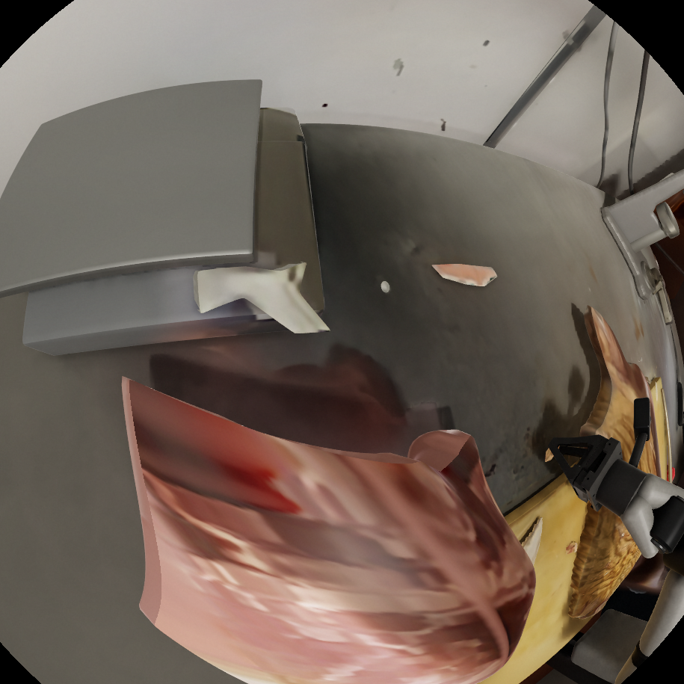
the grey scale @ column 137, row 211 depth (from camera): 179 mm.
the dark grey cable @ column 632, row 192 range from camera: 514 mm.
point column 382, row 415 depth: 302 mm.
depth at point column 431, row 638: 129 mm.
the grey clipping press @ column 632, row 226 to the white paper @ column 300, row 318 straight line: 965 mm.
3D distance between point column 185, row 339 and the dark grey cable @ column 632, row 192: 1123 mm.
the white paper @ column 300, row 318 camera depth: 230 mm.
far object the grey clipping press @ column 632, row 226 vs point column 185, row 339: The grey clipping press @ column 632, row 226.
